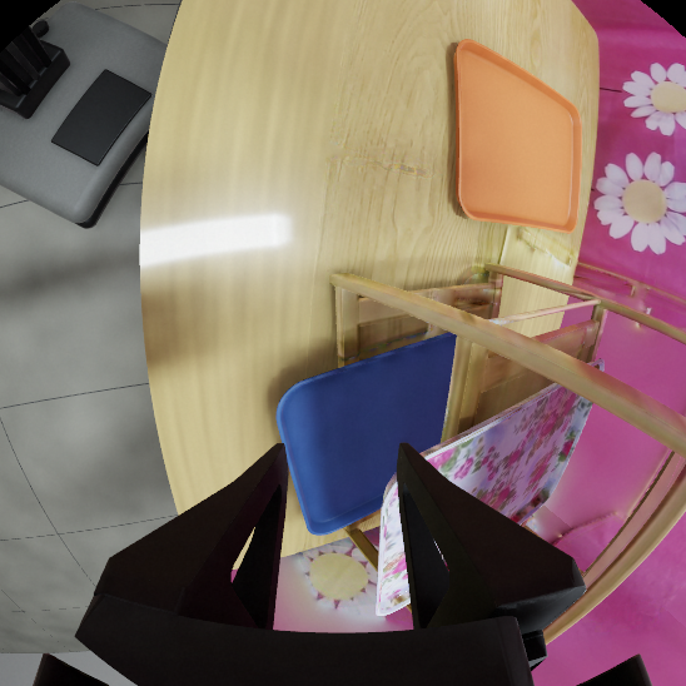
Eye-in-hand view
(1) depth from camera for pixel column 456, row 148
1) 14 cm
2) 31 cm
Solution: 2
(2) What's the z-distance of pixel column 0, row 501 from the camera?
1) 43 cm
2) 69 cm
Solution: 2
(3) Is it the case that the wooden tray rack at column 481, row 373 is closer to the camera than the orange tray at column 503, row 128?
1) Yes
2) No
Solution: 1
